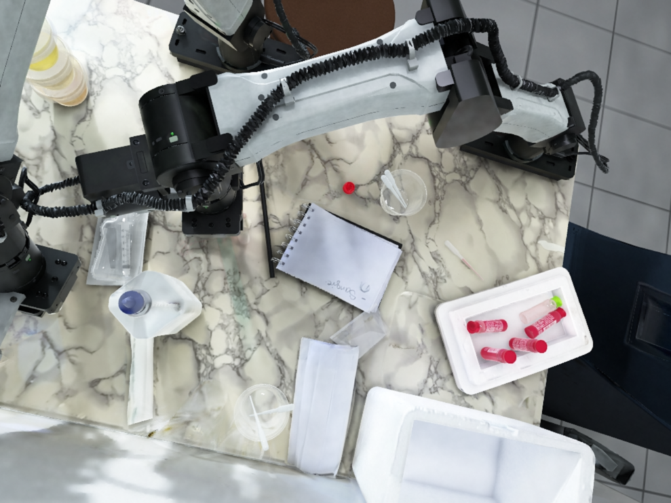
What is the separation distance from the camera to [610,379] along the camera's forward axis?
793mm

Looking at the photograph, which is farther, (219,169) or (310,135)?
(310,135)

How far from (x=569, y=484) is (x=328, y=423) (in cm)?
29.6

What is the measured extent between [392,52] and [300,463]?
0.520 m

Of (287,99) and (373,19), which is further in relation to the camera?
(373,19)

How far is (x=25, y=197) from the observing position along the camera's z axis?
406mm

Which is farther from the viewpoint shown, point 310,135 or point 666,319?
point 666,319

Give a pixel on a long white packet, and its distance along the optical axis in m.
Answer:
(141, 365), 0.576 m

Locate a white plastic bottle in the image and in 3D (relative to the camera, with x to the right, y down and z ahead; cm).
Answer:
(154, 306), at (-17.9, 5.5, 43.0)

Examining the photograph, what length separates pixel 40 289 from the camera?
44.0 centimetres

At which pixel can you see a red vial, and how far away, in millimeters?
(490, 327), 630 millimeters

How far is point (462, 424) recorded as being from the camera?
1.544 ft

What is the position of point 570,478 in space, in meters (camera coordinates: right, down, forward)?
(0.266, 0.257, 0.494)

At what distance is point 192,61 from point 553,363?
2.306ft

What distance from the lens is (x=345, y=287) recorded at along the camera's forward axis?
0.632 metres

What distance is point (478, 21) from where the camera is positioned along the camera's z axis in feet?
1.079

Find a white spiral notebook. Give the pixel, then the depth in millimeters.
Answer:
(350, 247), 641 millimeters

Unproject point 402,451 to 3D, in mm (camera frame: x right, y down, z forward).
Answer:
(70, 209, 455)

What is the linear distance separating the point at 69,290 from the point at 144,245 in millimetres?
149

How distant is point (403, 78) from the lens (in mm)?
330

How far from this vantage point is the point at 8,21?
261 millimetres
